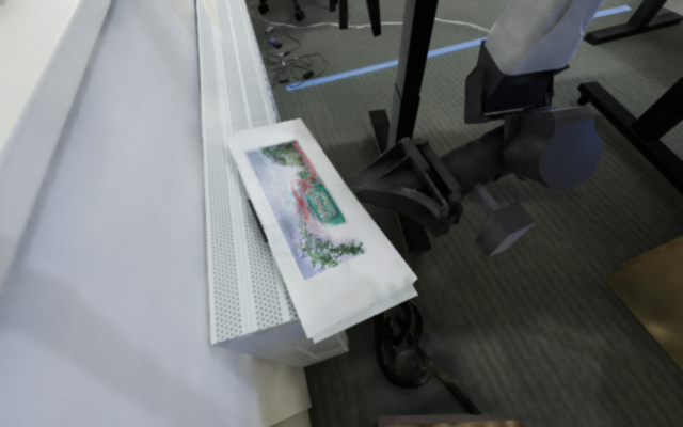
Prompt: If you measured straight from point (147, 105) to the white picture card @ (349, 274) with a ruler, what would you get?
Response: Roughly 28.0 centimetres

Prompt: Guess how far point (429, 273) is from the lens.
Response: Roughly 83.8 centimetres

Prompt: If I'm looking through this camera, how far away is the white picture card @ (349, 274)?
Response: Roughly 28.9 centimetres

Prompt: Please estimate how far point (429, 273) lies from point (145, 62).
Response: Roughly 80.8 centimetres

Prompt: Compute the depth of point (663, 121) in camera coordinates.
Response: Roughly 88.8 centimetres

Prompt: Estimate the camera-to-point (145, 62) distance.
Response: Roughly 31.5 centimetres

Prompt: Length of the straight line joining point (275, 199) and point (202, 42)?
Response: Roughly 48.0 centimetres

